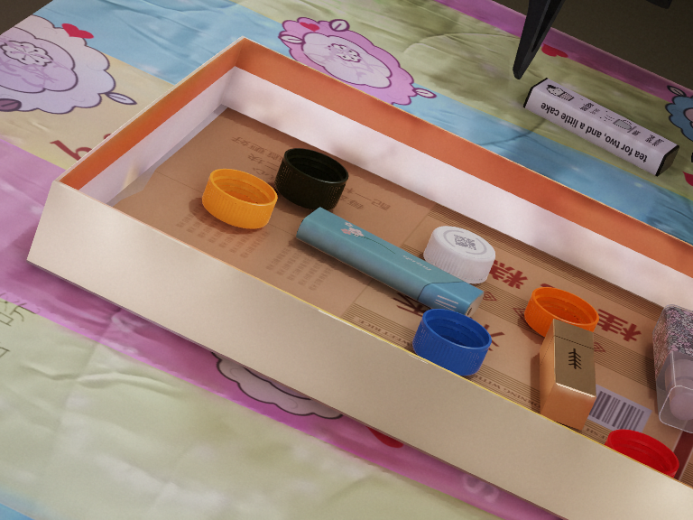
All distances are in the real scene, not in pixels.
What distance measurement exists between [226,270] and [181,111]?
0.172 meters

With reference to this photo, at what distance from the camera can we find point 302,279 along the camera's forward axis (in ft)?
3.736

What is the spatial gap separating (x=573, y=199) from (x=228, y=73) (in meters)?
0.170

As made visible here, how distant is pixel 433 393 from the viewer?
104.1cm

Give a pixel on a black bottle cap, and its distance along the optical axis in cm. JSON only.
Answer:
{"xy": [295, 180], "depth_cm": 119.7}

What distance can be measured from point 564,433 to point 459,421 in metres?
0.041

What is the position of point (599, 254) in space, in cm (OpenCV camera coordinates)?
(11.6, -0.3, 124.8)

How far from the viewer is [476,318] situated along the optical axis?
3.822 feet

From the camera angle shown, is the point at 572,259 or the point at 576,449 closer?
the point at 576,449

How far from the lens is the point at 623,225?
1241 millimetres

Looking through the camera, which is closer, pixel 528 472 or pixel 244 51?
pixel 528 472

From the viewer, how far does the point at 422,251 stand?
1.205m

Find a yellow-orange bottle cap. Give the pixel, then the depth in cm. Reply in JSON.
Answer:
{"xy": [239, 200], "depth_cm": 115.4}

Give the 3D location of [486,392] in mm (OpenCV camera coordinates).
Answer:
(53, 50, 1035)

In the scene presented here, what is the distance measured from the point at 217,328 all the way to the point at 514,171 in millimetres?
238

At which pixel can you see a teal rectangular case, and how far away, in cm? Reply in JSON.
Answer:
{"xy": [411, 281], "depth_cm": 115.3}

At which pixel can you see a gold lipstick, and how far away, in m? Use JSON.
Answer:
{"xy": [568, 350], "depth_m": 1.128}

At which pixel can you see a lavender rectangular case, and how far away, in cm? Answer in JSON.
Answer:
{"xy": [603, 133], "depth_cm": 139.6}

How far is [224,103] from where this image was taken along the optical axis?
1.275 metres

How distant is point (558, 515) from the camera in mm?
1042

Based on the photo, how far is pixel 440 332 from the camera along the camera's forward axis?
44.56 inches

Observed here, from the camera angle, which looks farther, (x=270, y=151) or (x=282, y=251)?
(x=270, y=151)

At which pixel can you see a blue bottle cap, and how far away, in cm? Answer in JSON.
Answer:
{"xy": [466, 347], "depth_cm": 110.4}
